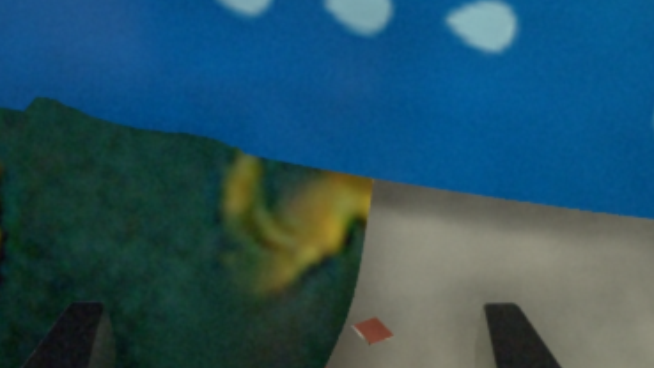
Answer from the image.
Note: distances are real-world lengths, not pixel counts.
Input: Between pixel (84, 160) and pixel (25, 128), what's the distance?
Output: ~0.9 cm.
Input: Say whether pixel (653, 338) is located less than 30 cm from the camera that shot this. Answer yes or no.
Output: Yes.
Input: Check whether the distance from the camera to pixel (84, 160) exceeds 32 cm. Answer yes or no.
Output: No.
